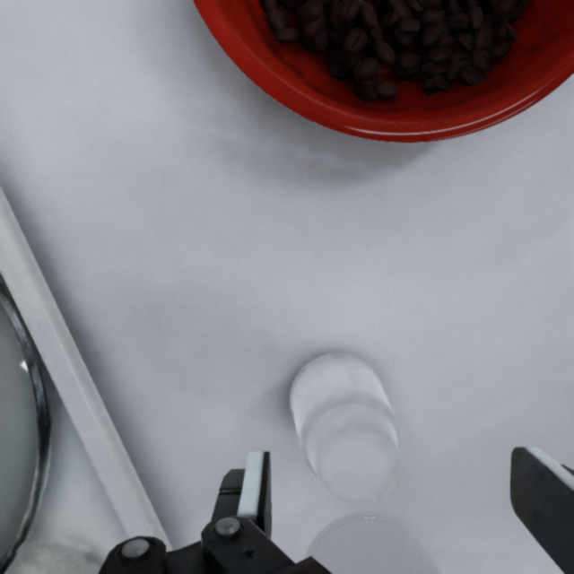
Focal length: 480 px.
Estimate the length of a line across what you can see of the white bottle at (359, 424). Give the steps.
Physical size: about 3.9 cm
Edges: (298, 440), (395, 416)
Size in the image = sqrt((395 - 298)^2 + (440 - 416)^2) = 100 px
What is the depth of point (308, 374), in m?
0.22
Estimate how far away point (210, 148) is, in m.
0.22
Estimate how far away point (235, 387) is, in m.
0.23
